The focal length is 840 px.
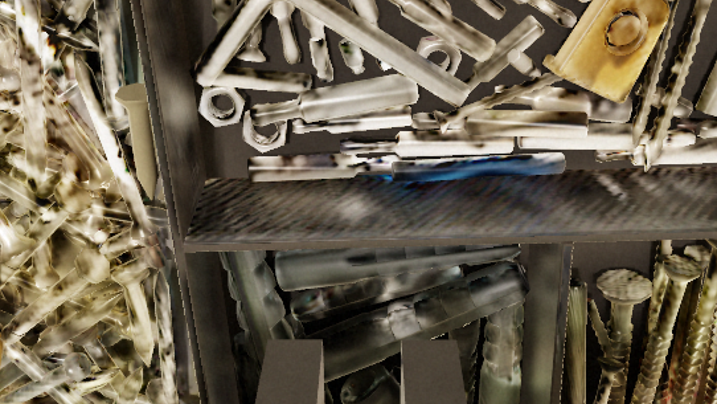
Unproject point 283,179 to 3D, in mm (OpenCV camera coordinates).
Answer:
(-12, -4, 138)

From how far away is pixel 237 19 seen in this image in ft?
0.404

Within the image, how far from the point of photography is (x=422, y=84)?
127 millimetres

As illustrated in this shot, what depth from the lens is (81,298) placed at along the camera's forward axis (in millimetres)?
148

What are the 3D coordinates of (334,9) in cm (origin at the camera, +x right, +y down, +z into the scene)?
(-0.4, -2.8, 12.2)

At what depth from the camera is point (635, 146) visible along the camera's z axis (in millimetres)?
134

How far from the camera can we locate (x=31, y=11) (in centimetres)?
12.0

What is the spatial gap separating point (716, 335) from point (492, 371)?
0.041m

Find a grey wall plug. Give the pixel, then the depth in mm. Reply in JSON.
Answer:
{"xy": [478, 294], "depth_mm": 140}

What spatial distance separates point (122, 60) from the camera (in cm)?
12.7

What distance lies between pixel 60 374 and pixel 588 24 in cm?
10.5

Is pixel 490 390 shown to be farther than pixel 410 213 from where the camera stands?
Yes

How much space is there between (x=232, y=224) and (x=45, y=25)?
0.131 ft

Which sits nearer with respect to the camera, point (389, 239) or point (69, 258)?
point (389, 239)

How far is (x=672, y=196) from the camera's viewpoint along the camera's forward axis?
0.133 metres

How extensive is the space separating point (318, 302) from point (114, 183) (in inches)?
1.59

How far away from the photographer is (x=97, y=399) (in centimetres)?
16.2
